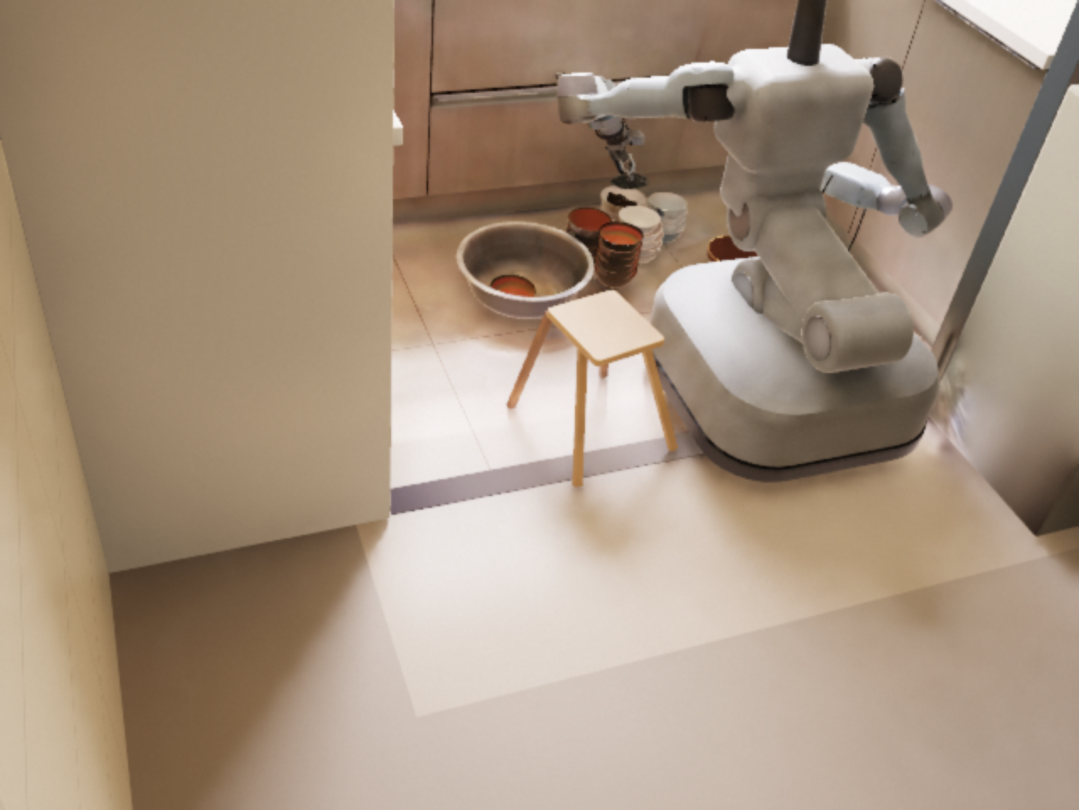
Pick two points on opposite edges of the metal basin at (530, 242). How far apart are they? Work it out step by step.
Actual size ≈ 35.4 cm
Edges: (460, 270), (593, 270)
Apparent size = 593 - 460 = 133 px
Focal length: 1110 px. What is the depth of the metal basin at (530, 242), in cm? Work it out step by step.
Depth = focal length * actual size / apparent size = 1110 * 35.4 / 133 = 295.4 cm
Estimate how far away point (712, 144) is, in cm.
341.8
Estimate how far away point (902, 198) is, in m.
2.726
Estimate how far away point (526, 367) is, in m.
2.608
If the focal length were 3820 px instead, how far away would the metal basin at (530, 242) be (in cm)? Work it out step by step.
Depth = focal length * actual size / apparent size = 3820 * 35.4 / 133 = 1016.8 cm
